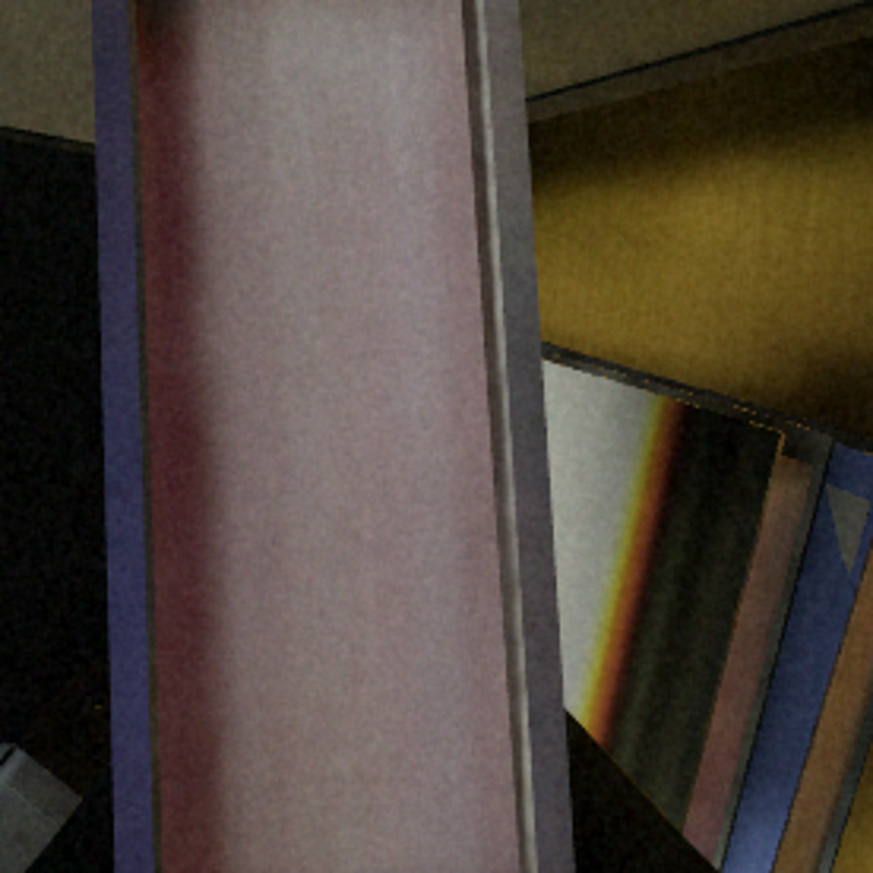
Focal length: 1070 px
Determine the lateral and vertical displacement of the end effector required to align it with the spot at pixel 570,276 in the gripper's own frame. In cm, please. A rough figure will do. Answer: right by 12 cm, down by 10 cm
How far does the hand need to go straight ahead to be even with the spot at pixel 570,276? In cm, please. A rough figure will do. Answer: 38 cm
